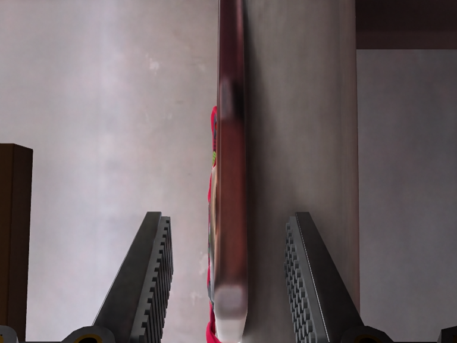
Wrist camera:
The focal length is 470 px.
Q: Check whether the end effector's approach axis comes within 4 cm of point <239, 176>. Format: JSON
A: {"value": true}
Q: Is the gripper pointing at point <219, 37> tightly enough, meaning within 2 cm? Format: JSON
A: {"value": false}
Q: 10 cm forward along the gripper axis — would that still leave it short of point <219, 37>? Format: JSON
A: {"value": false}
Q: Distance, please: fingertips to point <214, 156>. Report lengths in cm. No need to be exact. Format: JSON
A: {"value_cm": 41}
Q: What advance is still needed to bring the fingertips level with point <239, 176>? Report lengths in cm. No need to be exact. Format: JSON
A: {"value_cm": 1}
